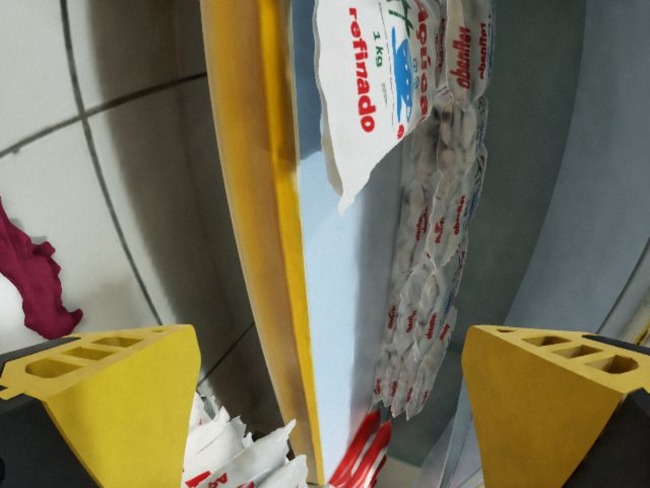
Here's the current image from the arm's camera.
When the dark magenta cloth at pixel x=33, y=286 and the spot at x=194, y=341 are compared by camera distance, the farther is the dark magenta cloth at pixel x=33, y=286.
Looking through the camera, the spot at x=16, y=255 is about twenty centimetres away.
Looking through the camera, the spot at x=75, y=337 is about six centimetres away.
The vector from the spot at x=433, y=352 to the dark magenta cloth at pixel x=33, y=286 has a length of sixty-five centimetres.
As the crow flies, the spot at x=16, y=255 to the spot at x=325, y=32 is twenty-nine centimetres.
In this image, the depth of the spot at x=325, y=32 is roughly fourteen centimetres.
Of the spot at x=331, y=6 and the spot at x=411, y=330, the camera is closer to the spot at x=331, y=6.
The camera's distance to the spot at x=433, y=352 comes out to sixty-three centimetres.
